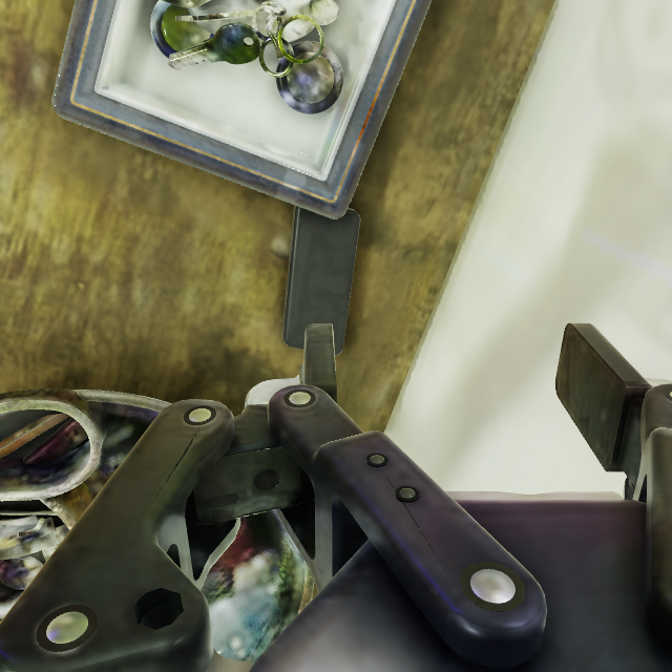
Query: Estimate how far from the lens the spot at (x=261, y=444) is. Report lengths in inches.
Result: 4.5 inches
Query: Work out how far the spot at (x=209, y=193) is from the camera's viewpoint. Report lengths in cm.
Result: 36.9 centimetres
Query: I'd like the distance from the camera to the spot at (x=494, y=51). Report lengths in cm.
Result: 36.7 centimetres
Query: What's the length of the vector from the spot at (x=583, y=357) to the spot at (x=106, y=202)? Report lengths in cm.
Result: 29.8 centimetres
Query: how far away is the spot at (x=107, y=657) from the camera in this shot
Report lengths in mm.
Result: 68 millimetres
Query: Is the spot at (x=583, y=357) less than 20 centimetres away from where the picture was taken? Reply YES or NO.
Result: YES
